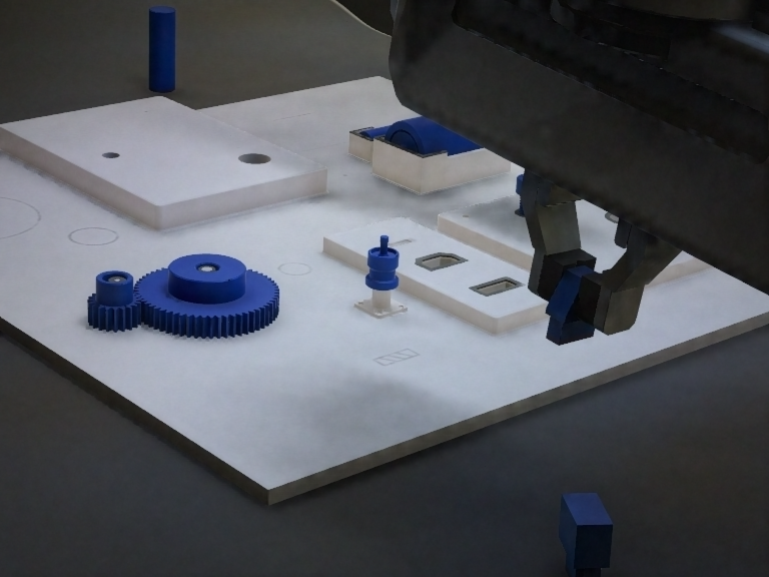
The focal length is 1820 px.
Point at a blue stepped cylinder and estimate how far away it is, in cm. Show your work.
Location: (388, 258)
Edge pixels: (382, 235), (382, 290)
Span in pixels = 290 - 235 = 55 px
True span ≈ 2.4 cm
Distance from the camera = focal length * true span / span in pixels = 1820 * 2.4 / 55 = 79.4 cm
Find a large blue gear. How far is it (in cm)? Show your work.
Location: (233, 290)
Edge pixels: (141, 296), (279, 296)
Span in pixels = 279 - 141 = 138 px
True span ≈ 5.9 cm
Distance from the camera = focal length * true span / span in pixels = 1820 * 5.9 / 138 = 77.8 cm
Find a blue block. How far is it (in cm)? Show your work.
Location: (568, 326)
Edge pixels: (569, 342), (571, 268)
Span in pixels = sqrt((571 - 569)^2 + (342 - 268)^2) = 74 px
True span ≈ 2.7 cm
Distance from the camera = focal length * true span / span in pixels = 1820 * 2.7 / 74 = 66.4 cm
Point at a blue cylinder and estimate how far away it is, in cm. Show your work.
Location: (159, 55)
Edge pixels: (162, 6), (162, 93)
Span in pixels = 93 - 6 = 87 px
True span ≈ 5.2 cm
Distance from the camera = focal length * true span / span in pixels = 1820 * 5.2 / 87 = 108.8 cm
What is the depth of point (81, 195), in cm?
91.0
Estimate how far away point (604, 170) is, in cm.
60.6
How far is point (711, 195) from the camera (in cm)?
57.4
